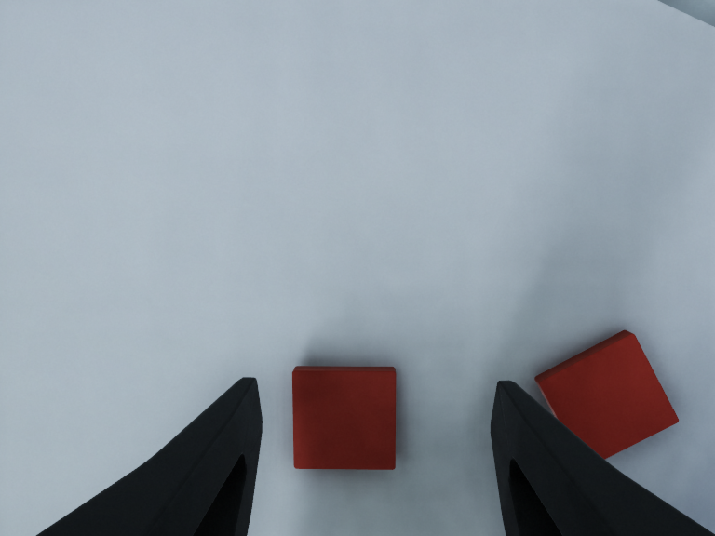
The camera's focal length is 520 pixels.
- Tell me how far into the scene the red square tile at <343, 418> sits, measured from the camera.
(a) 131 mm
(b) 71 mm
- (a) 131 mm
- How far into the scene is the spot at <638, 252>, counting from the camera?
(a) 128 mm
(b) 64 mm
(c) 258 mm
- (a) 128 mm
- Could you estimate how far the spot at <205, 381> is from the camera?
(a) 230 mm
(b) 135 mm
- (b) 135 mm
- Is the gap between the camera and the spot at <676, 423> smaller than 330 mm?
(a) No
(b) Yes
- (b) Yes
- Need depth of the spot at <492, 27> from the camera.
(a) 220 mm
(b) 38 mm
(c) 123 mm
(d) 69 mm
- (c) 123 mm
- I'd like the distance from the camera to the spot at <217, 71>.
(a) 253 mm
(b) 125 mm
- (b) 125 mm
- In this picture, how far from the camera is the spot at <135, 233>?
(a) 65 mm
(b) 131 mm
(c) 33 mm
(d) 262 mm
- (b) 131 mm
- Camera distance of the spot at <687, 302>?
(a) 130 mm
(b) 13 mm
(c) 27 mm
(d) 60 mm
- (a) 130 mm
